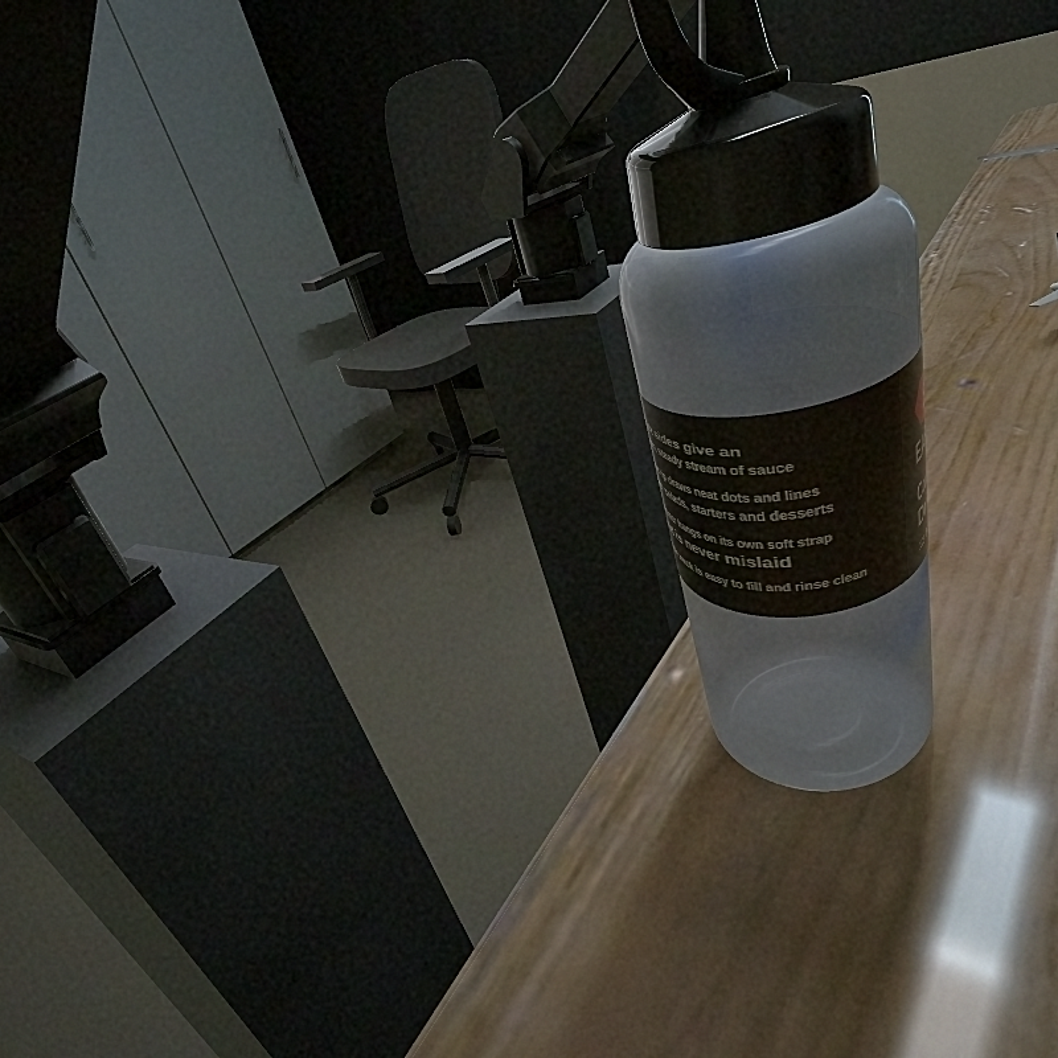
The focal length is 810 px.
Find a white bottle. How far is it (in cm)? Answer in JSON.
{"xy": [791, 396], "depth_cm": 15.6}
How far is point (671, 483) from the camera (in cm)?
18.6
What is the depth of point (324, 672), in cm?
45.4
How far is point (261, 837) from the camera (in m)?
0.426
